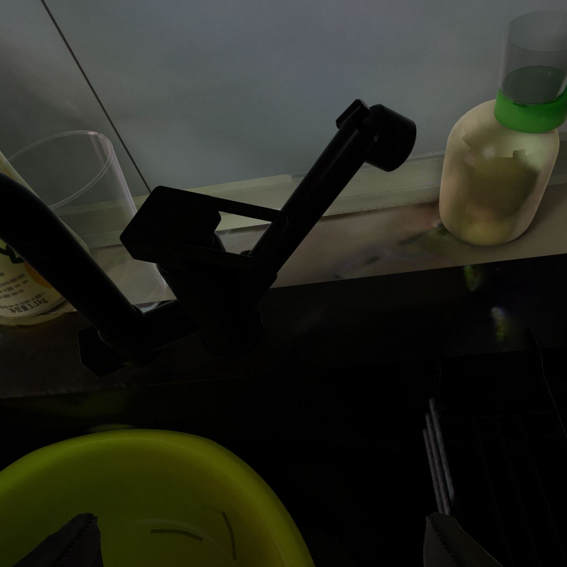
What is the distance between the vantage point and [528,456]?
0.303 metres

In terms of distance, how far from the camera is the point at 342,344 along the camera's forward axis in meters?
0.326

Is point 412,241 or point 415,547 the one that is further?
point 415,547

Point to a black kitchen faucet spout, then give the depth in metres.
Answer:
[32, 235], 0.209 metres

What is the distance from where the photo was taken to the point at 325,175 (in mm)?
254

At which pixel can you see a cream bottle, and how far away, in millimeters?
[504,190], 298 millimeters

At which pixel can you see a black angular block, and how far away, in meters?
[181, 214], 0.246 meters

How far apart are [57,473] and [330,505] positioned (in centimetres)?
24.6

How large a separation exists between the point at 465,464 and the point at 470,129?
30.3cm

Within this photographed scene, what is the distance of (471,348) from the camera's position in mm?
308

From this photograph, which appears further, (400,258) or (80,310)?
(400,258)

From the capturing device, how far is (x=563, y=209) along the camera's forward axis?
1.184ft

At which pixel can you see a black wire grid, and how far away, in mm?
[435,409], 307 mm

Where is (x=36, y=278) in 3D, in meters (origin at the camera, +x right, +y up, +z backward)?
(-0.195, 0.004, -0.363)

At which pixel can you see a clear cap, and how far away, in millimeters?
[528, 57], 243 millimeters

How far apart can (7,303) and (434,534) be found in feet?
1.240

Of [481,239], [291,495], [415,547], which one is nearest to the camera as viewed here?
[481,239]

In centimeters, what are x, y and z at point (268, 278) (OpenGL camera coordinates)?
(-0.9, 0.3, -29.4)

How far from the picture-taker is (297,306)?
35.1cm

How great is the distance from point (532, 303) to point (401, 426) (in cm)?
15.2

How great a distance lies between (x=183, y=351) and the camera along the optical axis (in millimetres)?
347

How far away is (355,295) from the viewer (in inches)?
13.68
